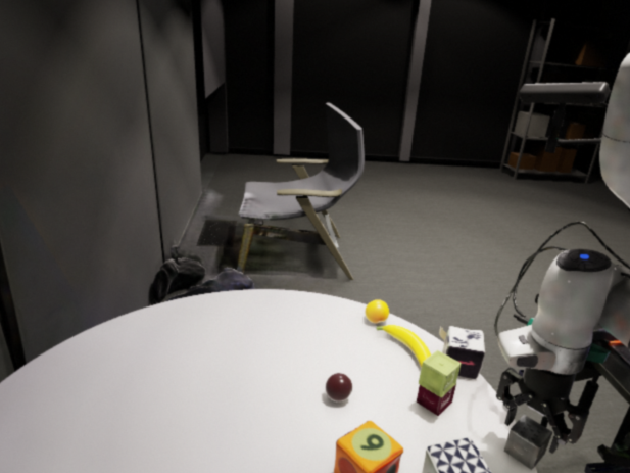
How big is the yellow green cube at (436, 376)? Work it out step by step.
Real size ≈ 7.3 cm
Endpoints: (429, 390), (448, 356)
Size in pixels = √((448 - 429)² + (390 - 356)²) = 39 px
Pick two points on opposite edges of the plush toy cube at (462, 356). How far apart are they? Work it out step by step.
Real size ≈ 10.3 cm
Endpoints: (462, 328), (462, 376)
Size in pixels = 376 - 328 = 48 px
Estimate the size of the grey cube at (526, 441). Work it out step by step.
Real size ≈ 7.5 cm
Endpoints: (515, 459), (539, 424)
Size in pixels = √((539 - 515)² + (459 - 424)²) = 42 px
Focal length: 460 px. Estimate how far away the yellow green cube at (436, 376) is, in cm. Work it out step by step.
Depth = focal length · real size / size in pixels = 460 · 7.3 / 39 = 86.1 cm
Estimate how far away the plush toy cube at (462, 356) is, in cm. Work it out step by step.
Depth = focal length · real size / size in pixels = 460 · 10.3 / 48 = 98.7 cm
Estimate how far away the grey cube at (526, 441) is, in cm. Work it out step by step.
Depth = focal length · real size / size in pixels = 460 · 7.5 / 42 = 82.1 cm
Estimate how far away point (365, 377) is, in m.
0.970
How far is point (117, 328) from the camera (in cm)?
104.5
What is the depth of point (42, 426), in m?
0.783
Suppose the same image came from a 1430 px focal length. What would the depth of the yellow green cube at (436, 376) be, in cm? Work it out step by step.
Depth = focal length · real size / size in pixels = 1430 · 7.3 / 39 = 267.7 cm
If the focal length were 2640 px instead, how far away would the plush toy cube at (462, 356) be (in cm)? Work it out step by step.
Depth = focal length · real size / size in pixels = 2640 · 10.3 / 48 = 566.5 cm
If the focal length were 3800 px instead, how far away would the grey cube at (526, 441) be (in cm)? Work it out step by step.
Depth = focal length · real size / size in pixels = 3800 · 7.5 / 42 = 678.6 cm
